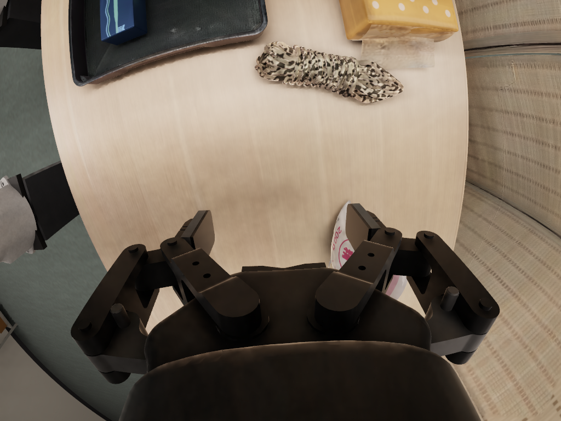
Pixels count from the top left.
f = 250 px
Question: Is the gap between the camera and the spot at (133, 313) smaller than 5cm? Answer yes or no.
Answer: No

